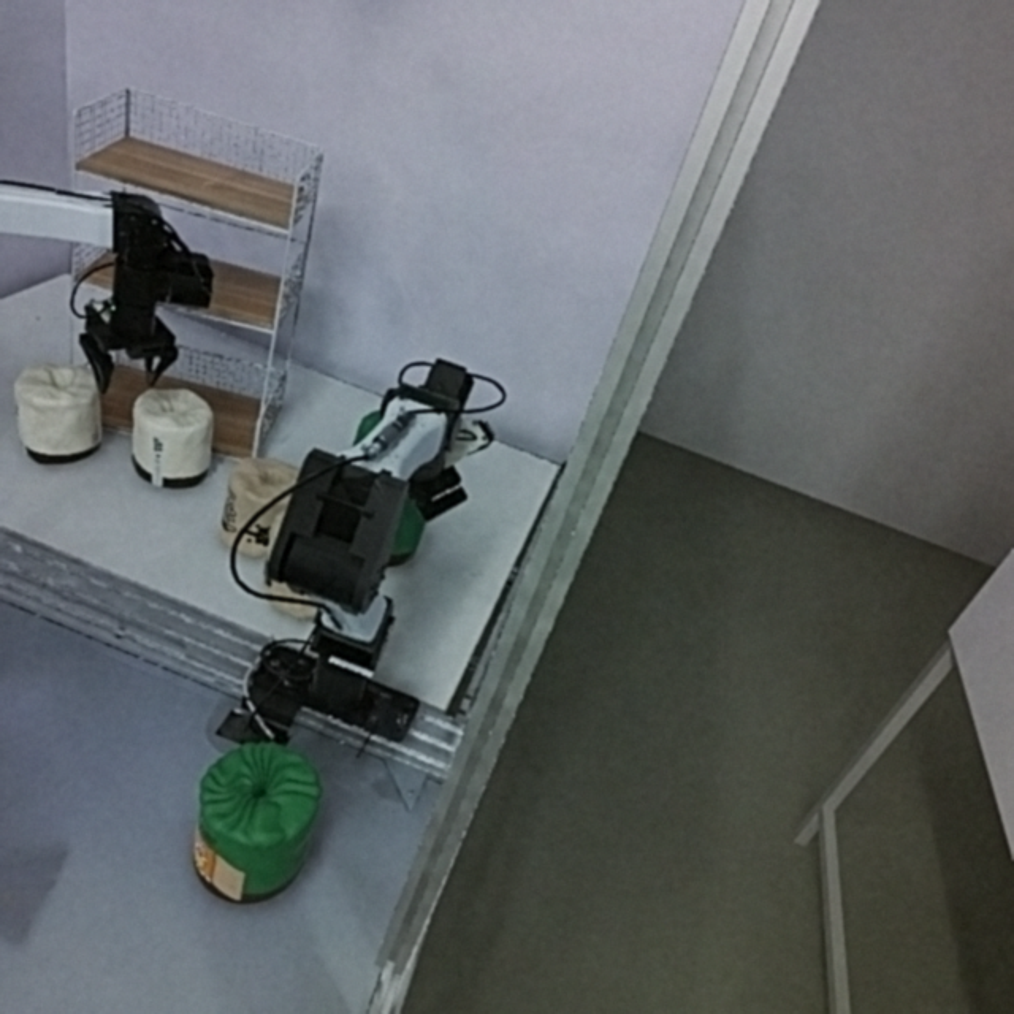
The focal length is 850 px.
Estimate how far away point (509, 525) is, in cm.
149.8
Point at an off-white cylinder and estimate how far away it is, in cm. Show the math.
Pixel: (184, 453)
Endpoints: (170, 489), (173, 389)
Apparent size = sqrt((173 - 170)^2 + (489 - 389)^2) = 100 px
True size: about 15.5 cm
Depth = focal length * true size / apparent size = 850 * 15.5 / 100 = 131.8 cm
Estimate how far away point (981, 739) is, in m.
1.471
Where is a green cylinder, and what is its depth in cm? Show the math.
Pixel: (268, 819)
Endpoints: (232, 902), (273, 741)
Apparent size = sqrt((273 - 232)^2 + (902 - 741)^2) = 166 px
True size: about 15.7 cm
Depth = focal length * true size / apparent size = 850 * 15.7 / 166 = 80.4 cm
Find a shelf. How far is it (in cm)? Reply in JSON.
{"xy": [184, 179], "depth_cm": 123.5}
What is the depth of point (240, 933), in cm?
83.2
